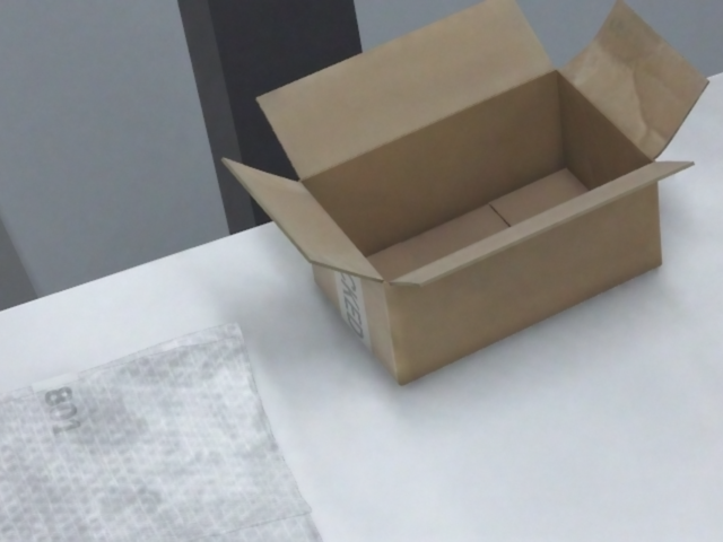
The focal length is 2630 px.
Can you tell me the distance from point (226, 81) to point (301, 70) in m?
0.08

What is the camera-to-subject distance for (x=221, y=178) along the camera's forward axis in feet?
9.00

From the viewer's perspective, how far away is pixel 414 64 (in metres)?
1.97

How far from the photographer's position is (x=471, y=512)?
1792 mm

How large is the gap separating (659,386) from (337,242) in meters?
0.25

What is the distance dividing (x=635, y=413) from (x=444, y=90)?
295 millimetres

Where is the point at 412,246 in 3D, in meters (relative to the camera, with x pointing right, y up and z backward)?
(0.039, 0.018, -2.002)

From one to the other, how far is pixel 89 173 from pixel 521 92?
1.48m

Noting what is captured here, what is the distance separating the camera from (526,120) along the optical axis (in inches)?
78.68

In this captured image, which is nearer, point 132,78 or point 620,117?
point 620,117

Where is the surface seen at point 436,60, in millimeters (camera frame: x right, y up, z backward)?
(56, 158, -1972)

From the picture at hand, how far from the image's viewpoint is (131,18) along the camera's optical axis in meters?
3.62

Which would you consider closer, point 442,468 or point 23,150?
point 442,468

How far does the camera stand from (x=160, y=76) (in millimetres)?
3515

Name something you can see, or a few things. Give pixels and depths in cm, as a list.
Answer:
- brown cardboard box (447,258): 182.3 cm

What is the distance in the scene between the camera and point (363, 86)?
1957 millimetres

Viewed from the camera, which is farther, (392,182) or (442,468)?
(392,182)

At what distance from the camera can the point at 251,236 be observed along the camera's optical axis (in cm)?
204.1
